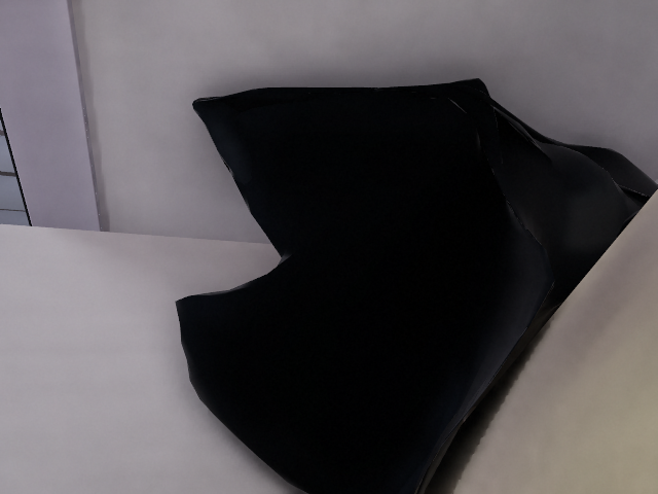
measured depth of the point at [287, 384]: 0.143 m
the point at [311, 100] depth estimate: 0.163 m
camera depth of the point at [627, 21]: 0.192 m
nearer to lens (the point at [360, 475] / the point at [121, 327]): the point at [360, 475]
